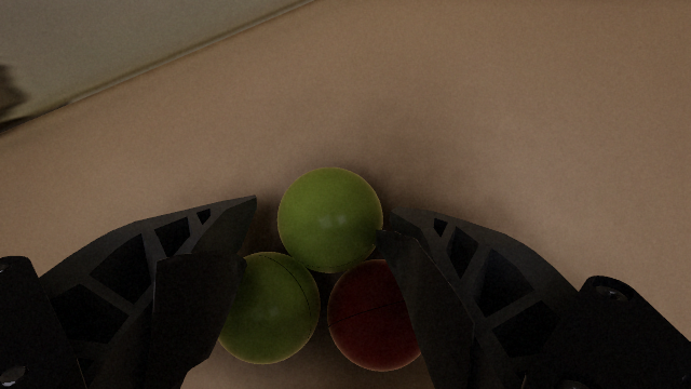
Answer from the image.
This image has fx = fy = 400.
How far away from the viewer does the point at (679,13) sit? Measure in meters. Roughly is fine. ~0.16m.
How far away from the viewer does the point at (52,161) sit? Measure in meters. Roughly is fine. ~0.15m.
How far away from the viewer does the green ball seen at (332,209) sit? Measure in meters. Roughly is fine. ~0.11m.
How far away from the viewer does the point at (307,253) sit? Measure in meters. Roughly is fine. ~0.12m.
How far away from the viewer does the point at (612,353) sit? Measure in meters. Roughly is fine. ~0.05m.
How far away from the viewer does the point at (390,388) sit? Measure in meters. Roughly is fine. ~0.14m.
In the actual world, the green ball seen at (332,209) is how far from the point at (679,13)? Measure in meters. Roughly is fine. ~0.16m.
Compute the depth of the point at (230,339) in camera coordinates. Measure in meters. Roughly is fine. ~0.11m.
